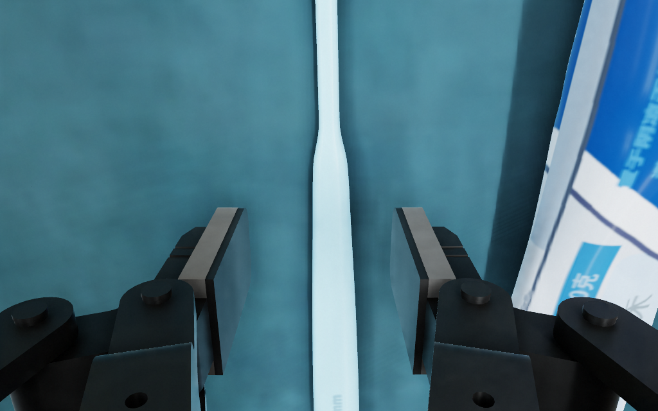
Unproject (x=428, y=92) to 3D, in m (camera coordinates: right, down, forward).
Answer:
(0.027, -0.031, 0.142)

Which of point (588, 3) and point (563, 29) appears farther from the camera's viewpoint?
point (563, 29)

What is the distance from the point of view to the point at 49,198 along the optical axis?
152 mm

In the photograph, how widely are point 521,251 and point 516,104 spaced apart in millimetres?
47

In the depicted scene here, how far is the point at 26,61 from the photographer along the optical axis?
0.449 feet

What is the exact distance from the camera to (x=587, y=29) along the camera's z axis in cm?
11.6

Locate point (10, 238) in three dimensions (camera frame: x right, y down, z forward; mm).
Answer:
(-97, 10, 157)

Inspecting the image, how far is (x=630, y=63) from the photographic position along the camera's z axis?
10.7cm

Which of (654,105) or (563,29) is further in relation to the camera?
(563,29)

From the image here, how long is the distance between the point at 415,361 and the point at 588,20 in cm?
8.4

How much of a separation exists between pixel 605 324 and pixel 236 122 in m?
0.103

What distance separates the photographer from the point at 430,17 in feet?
0.442

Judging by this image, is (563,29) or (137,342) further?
(563,29)

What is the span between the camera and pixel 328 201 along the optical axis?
0.146m

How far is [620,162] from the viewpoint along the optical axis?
115mm

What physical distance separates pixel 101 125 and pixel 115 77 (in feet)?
0.047

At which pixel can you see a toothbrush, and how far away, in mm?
[340, 323], 162 mm

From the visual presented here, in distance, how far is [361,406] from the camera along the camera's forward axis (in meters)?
0.186
